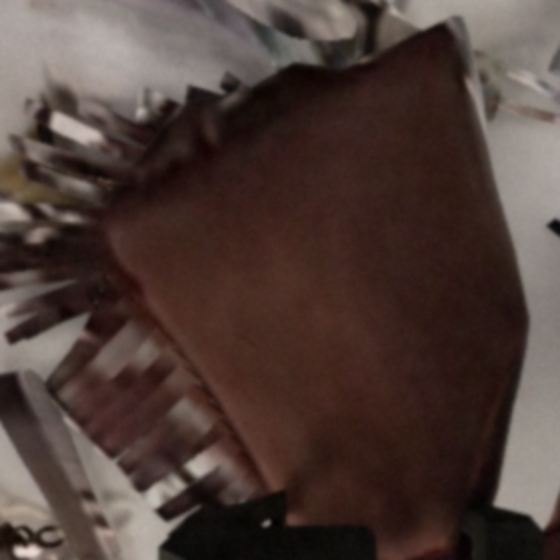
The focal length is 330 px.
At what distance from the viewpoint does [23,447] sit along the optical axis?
209 millimetres

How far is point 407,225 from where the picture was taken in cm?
11.6

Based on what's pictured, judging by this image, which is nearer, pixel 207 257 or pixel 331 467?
pixel 331 467

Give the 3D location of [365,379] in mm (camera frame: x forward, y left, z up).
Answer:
(115, -33, -38)

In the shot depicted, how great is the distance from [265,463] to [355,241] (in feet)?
0.439

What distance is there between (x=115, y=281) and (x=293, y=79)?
120mm

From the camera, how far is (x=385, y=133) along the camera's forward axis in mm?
123

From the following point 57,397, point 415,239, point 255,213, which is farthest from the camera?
point 57,397

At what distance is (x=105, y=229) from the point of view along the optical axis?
181 mm

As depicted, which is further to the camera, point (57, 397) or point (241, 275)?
point (57, 397)

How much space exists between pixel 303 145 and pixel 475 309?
0.297 ft

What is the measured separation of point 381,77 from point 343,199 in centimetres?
4.6

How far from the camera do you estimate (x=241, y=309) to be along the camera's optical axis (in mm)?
160

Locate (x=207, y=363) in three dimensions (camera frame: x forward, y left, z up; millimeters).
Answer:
(176, 32, -45)

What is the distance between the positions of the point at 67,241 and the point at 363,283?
14.2cm

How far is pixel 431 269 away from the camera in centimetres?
11.2

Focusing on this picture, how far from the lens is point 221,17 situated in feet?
0.506

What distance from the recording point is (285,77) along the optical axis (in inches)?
5.78

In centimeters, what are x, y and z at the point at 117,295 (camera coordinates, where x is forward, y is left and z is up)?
(18.6, 7.2, -1.2)

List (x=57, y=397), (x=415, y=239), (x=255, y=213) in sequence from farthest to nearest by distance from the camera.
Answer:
(x=57, y=397), (x=255, y=213), (x=415, y=239)

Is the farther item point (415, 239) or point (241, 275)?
point (241, 275)

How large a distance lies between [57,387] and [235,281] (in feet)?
0.423

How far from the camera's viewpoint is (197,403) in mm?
184
